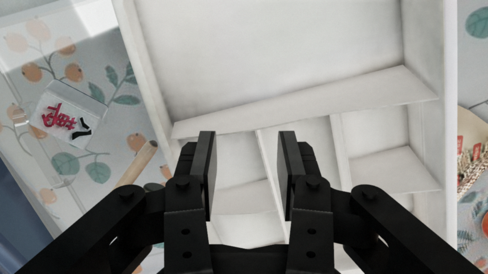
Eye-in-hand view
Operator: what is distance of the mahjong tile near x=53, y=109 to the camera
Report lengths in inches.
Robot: 11.6 in
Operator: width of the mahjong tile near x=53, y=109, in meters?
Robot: 0.043 m
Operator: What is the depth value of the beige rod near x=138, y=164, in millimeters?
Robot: 333 mm
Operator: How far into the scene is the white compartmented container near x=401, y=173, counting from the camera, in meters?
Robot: 0.259 m
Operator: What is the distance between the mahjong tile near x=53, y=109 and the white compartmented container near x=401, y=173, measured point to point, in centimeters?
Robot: 23.8 cm
